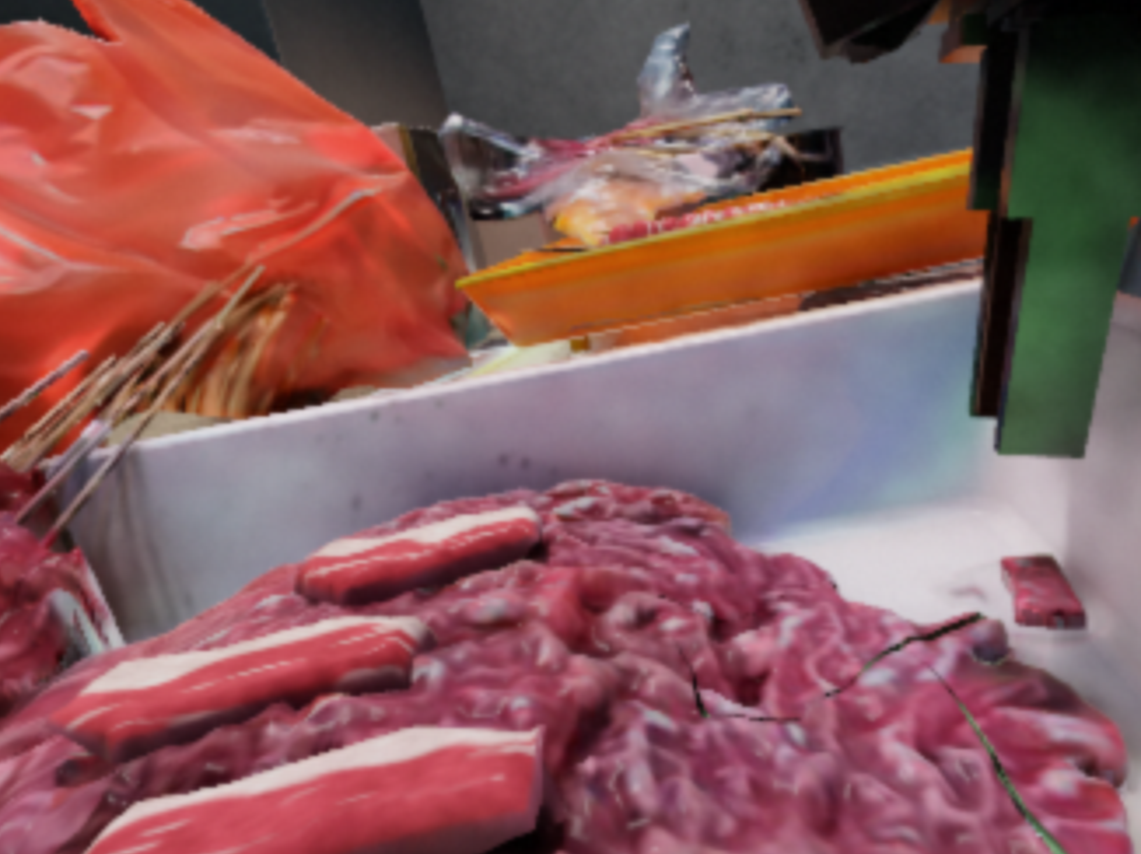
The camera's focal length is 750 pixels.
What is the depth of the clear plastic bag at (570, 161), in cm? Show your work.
True size ≈ 25.2 cm
Opposite edges: (465, 204), (765, 84)
Size in pixels = √((765 - 465)² + (204 - 84)²) = 323 px
Distance = focal length × true size / size in pixels = 750 × 25.2 / 323 = 58.5 cm
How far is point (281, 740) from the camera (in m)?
0.116
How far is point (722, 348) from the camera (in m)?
0.226
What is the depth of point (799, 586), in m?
0.174
